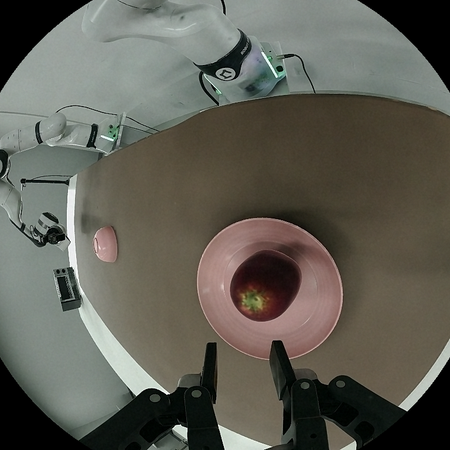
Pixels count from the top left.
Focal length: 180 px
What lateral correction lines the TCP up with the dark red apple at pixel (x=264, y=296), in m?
right 0.021

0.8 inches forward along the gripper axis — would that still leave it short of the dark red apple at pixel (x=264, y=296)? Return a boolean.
true

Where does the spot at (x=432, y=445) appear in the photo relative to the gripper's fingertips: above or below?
below

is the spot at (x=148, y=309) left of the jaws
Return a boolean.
true

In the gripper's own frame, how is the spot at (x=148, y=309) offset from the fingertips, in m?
left 0.208, down 0.156, forward 0.285

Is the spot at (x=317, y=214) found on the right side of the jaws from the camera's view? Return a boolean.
true

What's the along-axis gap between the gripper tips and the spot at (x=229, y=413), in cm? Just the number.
14.5

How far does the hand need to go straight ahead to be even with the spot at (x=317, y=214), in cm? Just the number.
10.1

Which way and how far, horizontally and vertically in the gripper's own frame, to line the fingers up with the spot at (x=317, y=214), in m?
right 0.097, up 0.089

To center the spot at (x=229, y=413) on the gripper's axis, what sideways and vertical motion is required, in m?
left 0.001, down 0.412

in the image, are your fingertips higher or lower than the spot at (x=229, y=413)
higher

